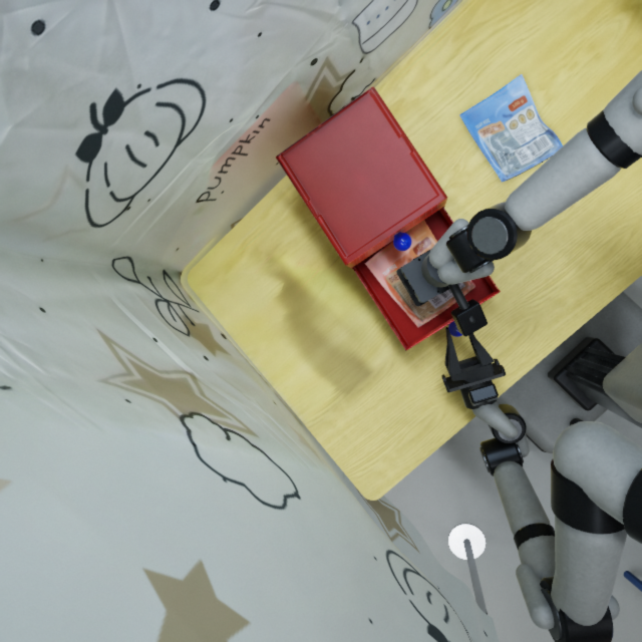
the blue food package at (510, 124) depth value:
103 cm
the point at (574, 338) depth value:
154 cm
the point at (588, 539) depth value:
63 cm
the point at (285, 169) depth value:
89 cm
